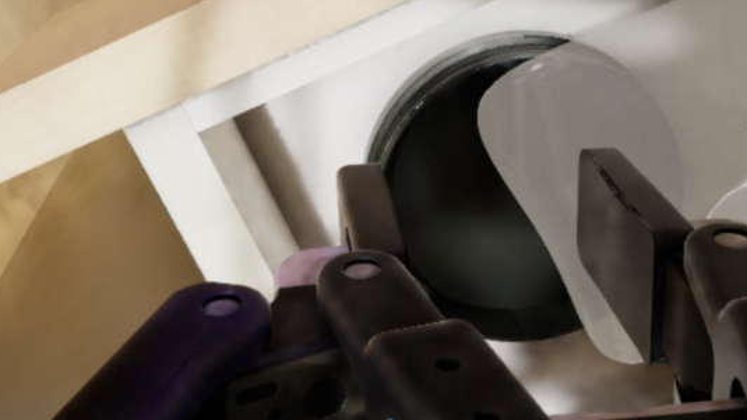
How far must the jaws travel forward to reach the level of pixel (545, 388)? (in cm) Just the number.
13

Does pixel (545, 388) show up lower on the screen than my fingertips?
yes

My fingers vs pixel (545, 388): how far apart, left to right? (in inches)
right by 2

